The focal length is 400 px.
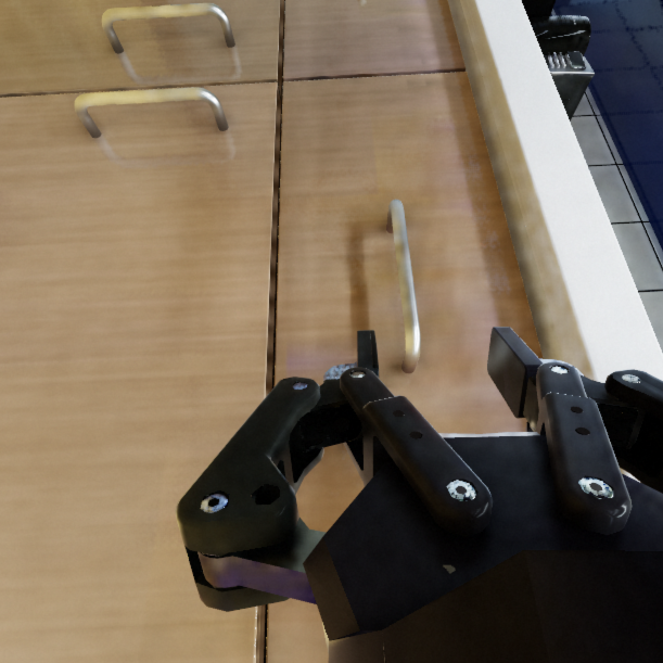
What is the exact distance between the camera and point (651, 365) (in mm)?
189

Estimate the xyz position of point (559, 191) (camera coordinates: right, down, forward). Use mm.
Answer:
(138, -84, 242)

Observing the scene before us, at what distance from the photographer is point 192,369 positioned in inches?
9.33

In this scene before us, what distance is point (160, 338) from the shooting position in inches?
9.76

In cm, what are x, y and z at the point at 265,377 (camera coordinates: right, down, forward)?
(-3.8, 2.7, 23.2)

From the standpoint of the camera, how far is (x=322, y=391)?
0.128 m

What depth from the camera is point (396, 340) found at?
0.779ft

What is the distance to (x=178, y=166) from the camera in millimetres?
314

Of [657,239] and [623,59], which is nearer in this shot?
[657,239]

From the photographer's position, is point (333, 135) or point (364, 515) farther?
point (333, 135)

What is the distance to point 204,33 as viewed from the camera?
0.392m

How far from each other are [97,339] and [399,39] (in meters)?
0.358

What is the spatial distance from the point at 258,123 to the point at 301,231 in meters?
0.117

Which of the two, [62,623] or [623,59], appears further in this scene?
[623,59]

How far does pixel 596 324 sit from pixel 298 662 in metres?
0.214

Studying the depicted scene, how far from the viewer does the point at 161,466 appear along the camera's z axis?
0.212 metres

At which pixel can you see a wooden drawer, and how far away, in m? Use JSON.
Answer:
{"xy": [355, 12], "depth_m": 0.395}

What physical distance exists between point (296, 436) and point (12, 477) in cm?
18.9
